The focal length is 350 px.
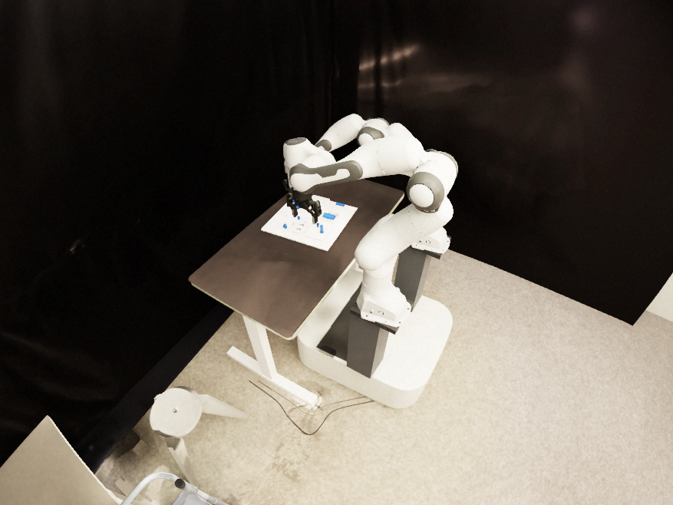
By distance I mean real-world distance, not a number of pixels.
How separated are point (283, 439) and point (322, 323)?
2.267 ft

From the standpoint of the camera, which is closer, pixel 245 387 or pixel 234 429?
pixel 234 429

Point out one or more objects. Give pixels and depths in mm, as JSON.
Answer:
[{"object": "stool", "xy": [159, 415], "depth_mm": 1340}]

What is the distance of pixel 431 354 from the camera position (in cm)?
179.3

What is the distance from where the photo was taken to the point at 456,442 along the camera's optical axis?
1.686 metres

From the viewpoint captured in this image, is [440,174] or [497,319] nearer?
[440,174]

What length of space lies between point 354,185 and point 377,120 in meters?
0.660

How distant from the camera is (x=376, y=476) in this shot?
156.6 centimetres

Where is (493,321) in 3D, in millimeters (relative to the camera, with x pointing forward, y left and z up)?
(2305, -1120, -487)

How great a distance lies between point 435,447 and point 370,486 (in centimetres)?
41.5

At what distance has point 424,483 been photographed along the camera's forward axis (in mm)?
1526

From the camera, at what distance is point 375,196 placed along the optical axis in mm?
2027

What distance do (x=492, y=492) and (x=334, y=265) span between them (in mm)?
1493

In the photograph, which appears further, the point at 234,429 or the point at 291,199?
the point at 234,429

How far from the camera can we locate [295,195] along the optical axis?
1.246 metres

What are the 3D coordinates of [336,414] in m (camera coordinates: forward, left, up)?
(1.834, -0.005, -0.910)

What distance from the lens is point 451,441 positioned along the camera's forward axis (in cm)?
169.2

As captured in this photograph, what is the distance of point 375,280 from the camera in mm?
1259
